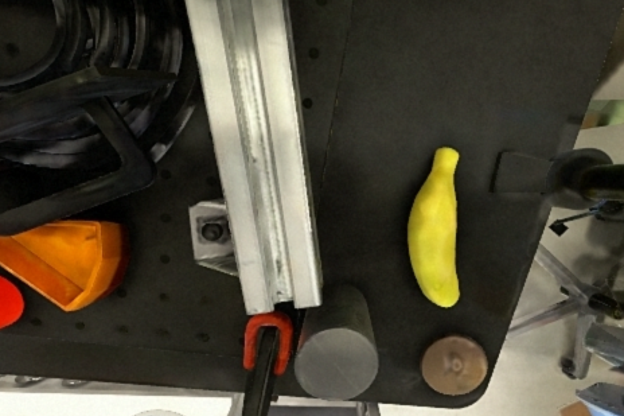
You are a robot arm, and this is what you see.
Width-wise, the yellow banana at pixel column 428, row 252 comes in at 2.9 centimetres.
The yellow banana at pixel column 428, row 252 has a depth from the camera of 17.5 centimetres.
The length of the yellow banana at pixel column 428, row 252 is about 8.6 centimetres.
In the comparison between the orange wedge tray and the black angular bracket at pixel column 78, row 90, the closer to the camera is the black angular bracket.
